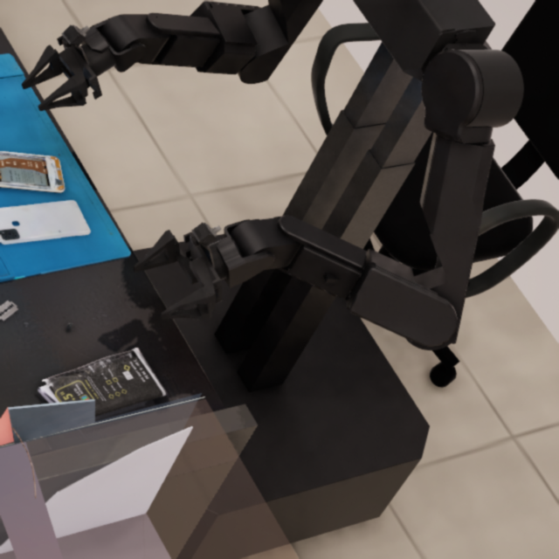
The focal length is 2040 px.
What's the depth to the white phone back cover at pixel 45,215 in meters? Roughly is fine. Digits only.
3.2
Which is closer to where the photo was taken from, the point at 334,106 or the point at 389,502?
point at 389,502
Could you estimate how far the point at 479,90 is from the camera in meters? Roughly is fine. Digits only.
3.0
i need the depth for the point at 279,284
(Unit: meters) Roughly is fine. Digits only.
3.8
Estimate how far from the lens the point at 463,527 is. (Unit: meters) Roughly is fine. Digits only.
4.2
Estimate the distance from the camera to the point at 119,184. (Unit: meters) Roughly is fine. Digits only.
4.5
